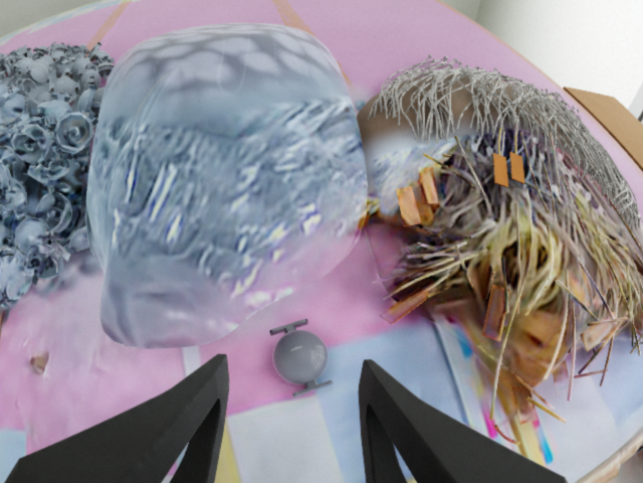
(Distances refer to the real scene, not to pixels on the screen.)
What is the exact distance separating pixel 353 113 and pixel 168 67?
0.12 m

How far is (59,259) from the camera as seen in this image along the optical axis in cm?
15.3

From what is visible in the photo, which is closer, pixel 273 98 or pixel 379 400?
pixel 379 400

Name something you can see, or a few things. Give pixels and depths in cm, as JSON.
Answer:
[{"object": "grey dome cap", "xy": [306, 348], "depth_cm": 14.1}, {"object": "orange-brown rectangular tag", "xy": [498, 162], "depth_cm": 18.6}, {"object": "translucent plastic bag", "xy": [235, 114], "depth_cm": 14.0}]

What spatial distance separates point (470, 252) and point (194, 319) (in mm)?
125

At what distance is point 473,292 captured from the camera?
0.16 meters

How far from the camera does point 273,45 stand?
190 mm

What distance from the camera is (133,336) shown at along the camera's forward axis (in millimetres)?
109

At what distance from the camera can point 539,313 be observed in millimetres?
135

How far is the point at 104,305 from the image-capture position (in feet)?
0.35

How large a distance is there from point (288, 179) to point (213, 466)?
0.348 ft

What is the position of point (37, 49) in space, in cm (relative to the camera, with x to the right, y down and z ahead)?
(-39.2, -27.7, 33.7)

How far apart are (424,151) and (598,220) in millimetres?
115

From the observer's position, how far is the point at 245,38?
0.593 ft

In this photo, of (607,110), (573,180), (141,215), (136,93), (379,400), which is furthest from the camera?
(607,110)

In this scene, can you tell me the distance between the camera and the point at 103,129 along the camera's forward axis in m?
0.15

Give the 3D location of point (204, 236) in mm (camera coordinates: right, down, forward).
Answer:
(-42, -2, 125)

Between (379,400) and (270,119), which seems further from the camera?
(270,119)
